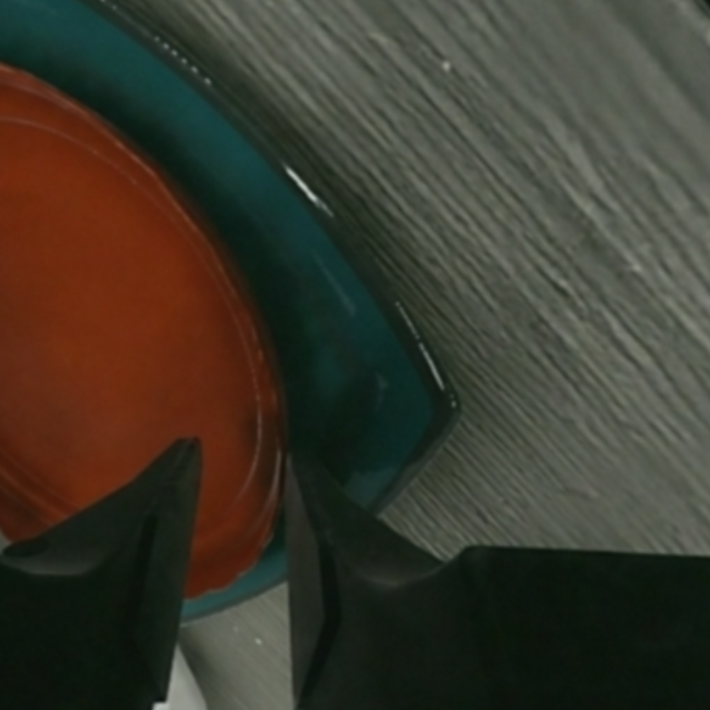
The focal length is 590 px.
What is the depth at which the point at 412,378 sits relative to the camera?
12.6 centimetres

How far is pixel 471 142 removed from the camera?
127mm

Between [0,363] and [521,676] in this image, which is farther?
[0,363]

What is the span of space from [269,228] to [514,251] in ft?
0.169

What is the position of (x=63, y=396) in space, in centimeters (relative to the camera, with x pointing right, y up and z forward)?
(-10.1, -1.4, 19.0)

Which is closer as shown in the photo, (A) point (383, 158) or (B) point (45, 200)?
(A) point (383, 158)

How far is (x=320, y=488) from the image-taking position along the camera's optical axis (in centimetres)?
11.3

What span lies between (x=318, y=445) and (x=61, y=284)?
0.090m

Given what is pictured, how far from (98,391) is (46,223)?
5.5 centimetres

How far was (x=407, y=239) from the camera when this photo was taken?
140 mm

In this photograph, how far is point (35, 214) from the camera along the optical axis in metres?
0.159

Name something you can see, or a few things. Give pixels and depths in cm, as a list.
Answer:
- orange scalloped plate (78, 363): 18.0 cm

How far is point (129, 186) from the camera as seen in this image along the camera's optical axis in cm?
14.5

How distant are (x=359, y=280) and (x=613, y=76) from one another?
0.175 feet

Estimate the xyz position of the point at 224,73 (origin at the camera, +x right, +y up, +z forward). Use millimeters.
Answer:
(-30, 62, 137)

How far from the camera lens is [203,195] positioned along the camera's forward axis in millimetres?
140

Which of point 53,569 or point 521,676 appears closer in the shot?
point 521,676

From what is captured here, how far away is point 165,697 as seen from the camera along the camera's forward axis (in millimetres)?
107
